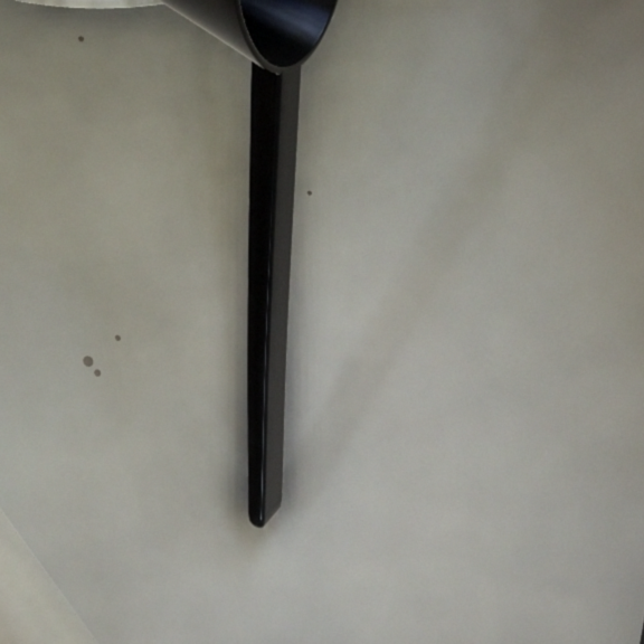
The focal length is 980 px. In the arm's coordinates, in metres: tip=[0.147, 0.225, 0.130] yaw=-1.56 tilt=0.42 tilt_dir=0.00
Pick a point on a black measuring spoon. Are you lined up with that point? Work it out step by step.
Black measuring spoon: pixel (287, 26)
Spot straight below the gripper: (256, 525)
Gap right in the picture ≈ 0.003 m
Gap up in the picture ≈ 0.076 m
Picture right, in the arm's axes = (cos(yaw), sin(yaw)) = (cos(-1.56), sin(-1.56)) = (0.011, -1.000)
Picture up, in the arm's axes = (-sin(yaw), cos(yaw)) = (1.000, 0.011)
Move = gap right * picture right + gap up * picture up = 0.003 * (0.011, -1.000) + 0.076 * (1.000, 0.011) = (0.076, -0.002) m
New position = tip + move = (0.147, 0.225) + (0.076, -0.002) = (0.223, 0.223) m
Distance to move = sqrt(0.076^2 + (-0.002)^2) = 0.076 m
Lined up (within 0.02 m)? 0.076 >= 0.02, so no
